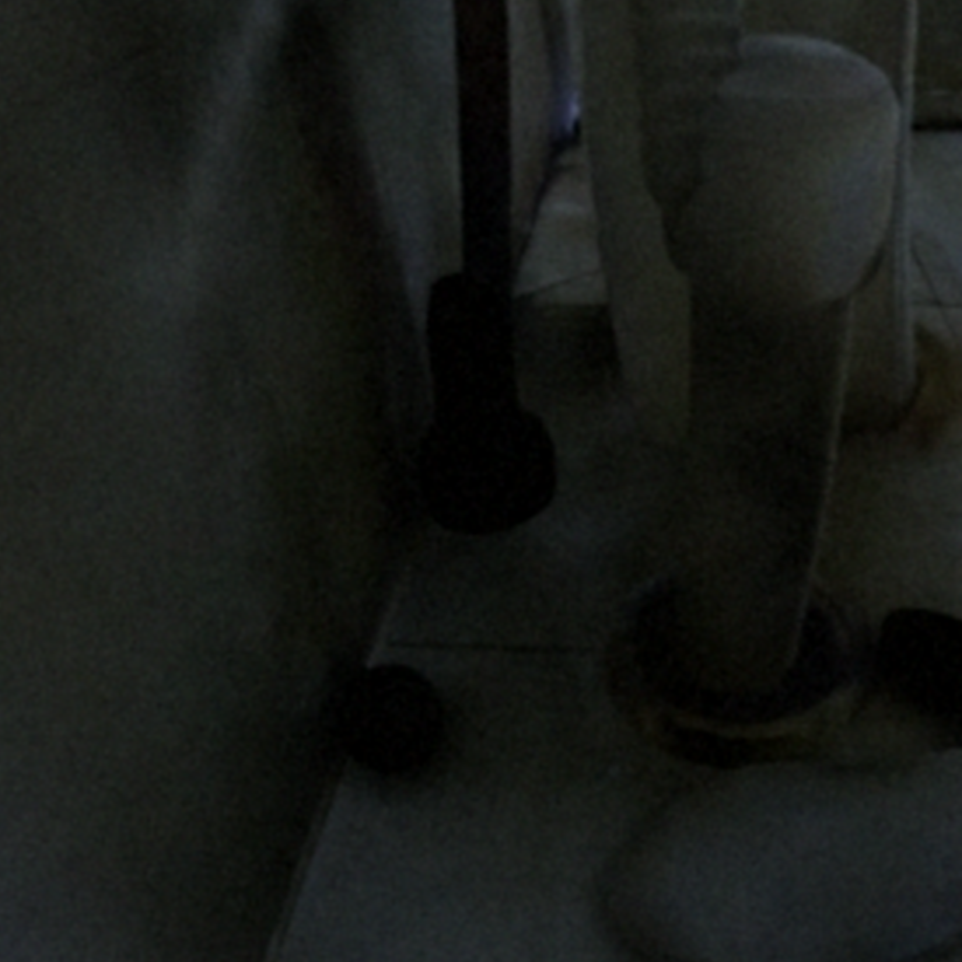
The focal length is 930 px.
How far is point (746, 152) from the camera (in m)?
0.197
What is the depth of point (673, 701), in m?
0.332
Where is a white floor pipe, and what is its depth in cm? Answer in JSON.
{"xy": [771, 173], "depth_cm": 19.7}
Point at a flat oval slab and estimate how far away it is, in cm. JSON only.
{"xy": [883, 855], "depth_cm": 26.5}
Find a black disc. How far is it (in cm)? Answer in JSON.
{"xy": [372, 704], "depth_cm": 33.5}
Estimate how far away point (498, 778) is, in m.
0.330
